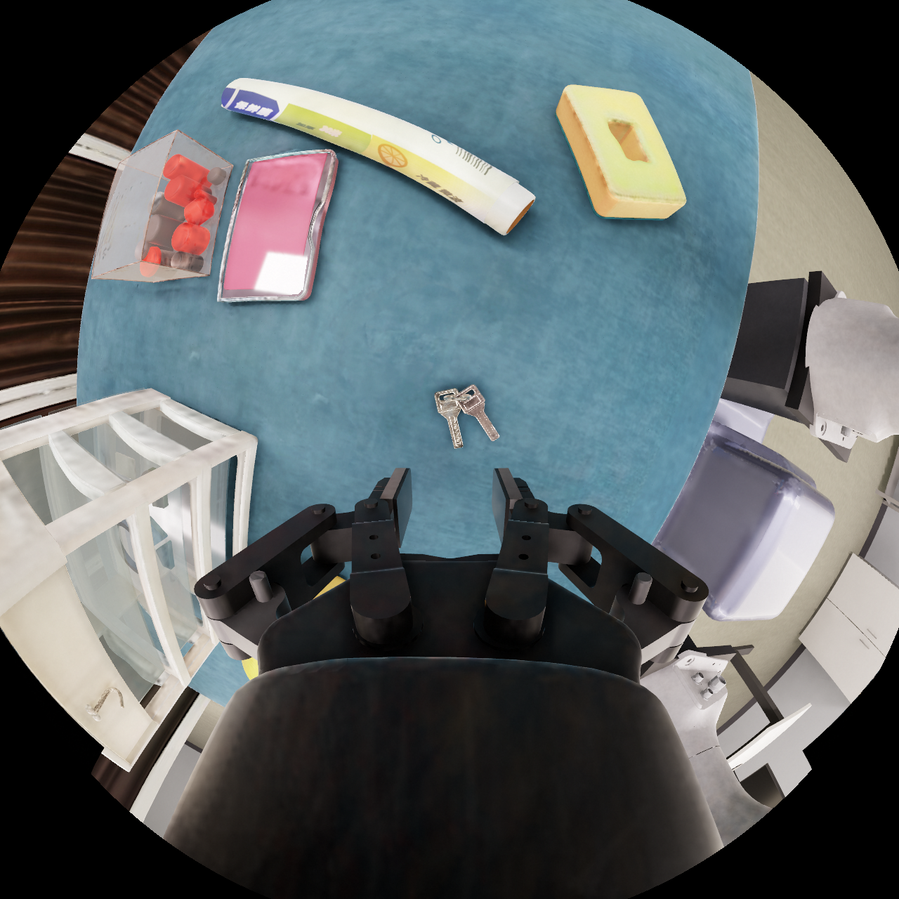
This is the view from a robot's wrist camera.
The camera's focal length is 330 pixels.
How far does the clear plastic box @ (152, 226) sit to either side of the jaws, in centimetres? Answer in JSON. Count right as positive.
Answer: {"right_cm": -20.5}
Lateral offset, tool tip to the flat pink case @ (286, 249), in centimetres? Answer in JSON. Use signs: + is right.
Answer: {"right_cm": -11.9}
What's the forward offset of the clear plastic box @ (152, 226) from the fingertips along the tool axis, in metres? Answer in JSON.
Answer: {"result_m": 0.019}
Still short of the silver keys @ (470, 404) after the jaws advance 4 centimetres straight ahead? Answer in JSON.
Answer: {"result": true}
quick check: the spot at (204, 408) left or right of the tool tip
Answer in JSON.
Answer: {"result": "left"}
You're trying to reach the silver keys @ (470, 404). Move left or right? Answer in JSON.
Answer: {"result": "right"}
